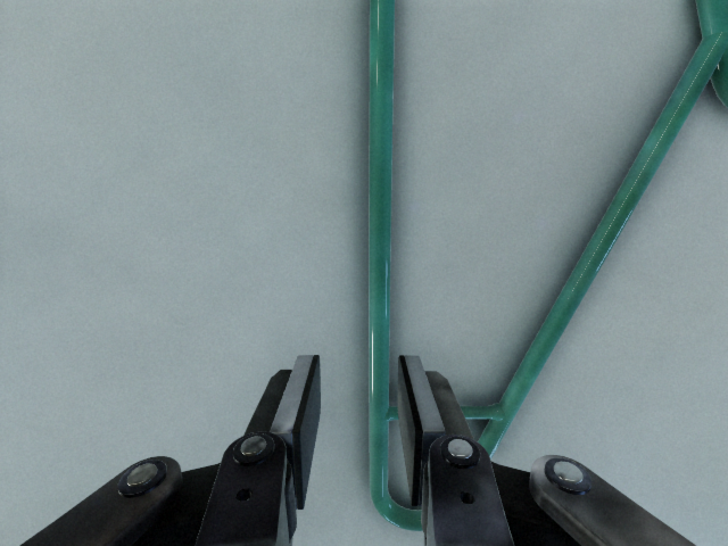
1. State whether pixel (395, 190) appears left or right of the gripper.
right
2. Is the arm lined up on pixel (207, 404), give or take 4 centimetres?
no
3. Pixel (170, 35), left of the hand or right of it?
left
4. In the approach direction, what's the distance between the fingertips and pixel (170, 35) in centimeters?
4.6 centimetres
5. For pointing straight at pixel (395, 190), is the needed shift up or down in the camera frame?
up
